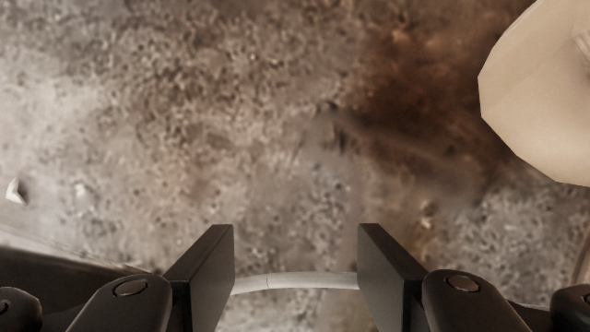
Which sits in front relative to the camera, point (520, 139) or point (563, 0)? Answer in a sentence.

Of the two, point (520, 139) and point (563, 0), the one nearest the camera is point (563, 0).

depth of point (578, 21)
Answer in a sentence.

Point (578, 21) has a depth from the camera of 7.7 cm.

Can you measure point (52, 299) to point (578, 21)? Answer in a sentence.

The actual distance between point (52, 299) and point (578, 21) is close to 24.8 cm.

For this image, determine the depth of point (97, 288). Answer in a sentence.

Point (97, 288) lies at roughly 14.2 cm from the camera.

